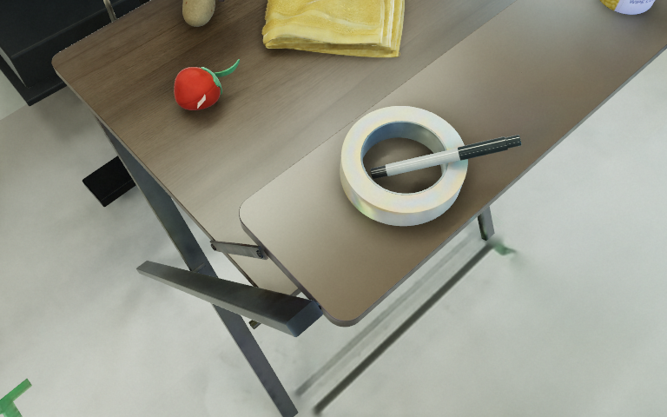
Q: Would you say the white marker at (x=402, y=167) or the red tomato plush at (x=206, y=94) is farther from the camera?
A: The red tomato plush
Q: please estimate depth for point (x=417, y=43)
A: 85 centimeters
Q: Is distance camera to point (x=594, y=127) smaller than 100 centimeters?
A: No
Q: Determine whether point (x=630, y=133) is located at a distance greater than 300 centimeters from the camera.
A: No
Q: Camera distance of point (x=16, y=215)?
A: 152 centimeters
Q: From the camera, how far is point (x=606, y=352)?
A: 138 centimeters
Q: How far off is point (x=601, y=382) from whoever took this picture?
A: 135 centimeters
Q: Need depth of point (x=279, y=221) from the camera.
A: 57 centimeters
